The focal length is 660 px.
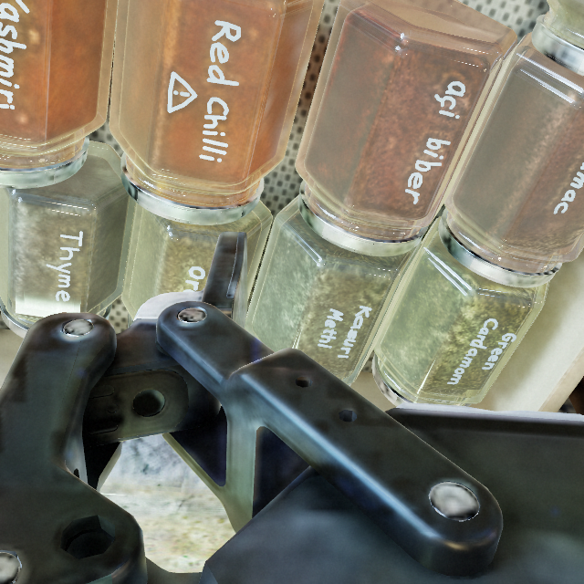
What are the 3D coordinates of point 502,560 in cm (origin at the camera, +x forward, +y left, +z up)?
(7.6, -2.4, -3.1)

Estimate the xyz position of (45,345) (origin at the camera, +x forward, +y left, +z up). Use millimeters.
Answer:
(105, 39, -8)

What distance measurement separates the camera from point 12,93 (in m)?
0.23

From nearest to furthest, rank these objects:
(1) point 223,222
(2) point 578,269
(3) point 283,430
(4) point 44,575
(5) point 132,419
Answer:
(4) point 44,575 → (3) point 283,430 → (5) point 132,419 → (1) point 223,222 → (2) point 578,269

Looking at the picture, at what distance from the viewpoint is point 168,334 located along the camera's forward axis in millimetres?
110

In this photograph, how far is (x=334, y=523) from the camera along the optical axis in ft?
0.26

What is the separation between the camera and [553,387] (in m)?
0.35

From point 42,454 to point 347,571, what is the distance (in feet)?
0.13

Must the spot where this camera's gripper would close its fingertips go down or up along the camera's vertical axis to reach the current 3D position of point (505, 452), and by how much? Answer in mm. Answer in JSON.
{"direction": "down", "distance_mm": 32}

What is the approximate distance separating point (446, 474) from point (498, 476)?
1.3cm

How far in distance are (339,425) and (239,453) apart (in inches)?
0.89

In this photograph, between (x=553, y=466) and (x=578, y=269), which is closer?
(x=553, y=466)

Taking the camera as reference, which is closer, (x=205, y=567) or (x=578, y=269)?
(x=205, y=567)

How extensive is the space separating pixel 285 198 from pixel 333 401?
27.1 cm

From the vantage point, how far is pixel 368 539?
78mm

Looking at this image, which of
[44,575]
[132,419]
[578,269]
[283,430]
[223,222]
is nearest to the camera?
[44,575]

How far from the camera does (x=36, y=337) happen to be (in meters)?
0.11

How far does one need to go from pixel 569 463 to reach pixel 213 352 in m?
0.06

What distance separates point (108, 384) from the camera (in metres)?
0.11

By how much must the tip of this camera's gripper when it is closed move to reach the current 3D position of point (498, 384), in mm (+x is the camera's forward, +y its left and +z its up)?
(228, -93, -66)

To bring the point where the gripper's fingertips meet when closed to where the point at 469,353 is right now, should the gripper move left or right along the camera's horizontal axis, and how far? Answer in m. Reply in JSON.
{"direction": "right", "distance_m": 0.059}

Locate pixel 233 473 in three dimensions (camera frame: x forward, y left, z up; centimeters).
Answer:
(10.5, 0.9, -2.9)

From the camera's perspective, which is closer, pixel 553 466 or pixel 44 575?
pixel 44 575

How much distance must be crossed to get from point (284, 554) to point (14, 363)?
0.05 m

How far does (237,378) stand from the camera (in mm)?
96

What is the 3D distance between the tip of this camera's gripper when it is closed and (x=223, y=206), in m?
0.13

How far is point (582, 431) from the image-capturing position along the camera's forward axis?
0.322 feet
